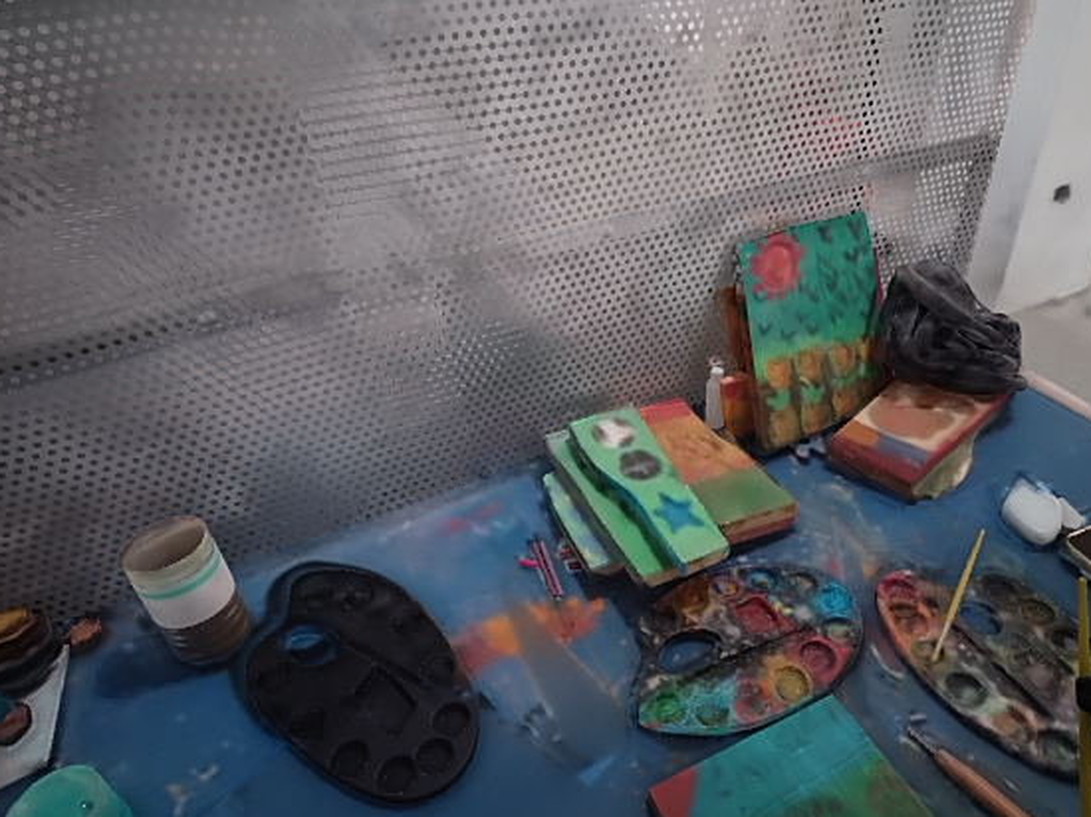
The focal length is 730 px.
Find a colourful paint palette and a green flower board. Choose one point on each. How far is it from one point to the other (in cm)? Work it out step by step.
Colourful paint palette: at (764, 671), depth ≈ 58.7 cm
Green flower board: at (818, 342), depth ≈ 82.4 cm
Offset across the image ≈ 30.3 cm
Depth offset = 82.4 − 58.7 = 23.7 cm
Distance = √(offset across the image² + depth offset²) = √(30.3² + 23.7²) = 38.5 cm
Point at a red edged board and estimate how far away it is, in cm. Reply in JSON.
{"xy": [923, 425], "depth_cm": 79.3}
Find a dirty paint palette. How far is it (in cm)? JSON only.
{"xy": [1040, 687], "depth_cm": 57.5}
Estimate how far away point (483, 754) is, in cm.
55.1
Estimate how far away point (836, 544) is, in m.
0.706
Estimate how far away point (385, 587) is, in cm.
67.0
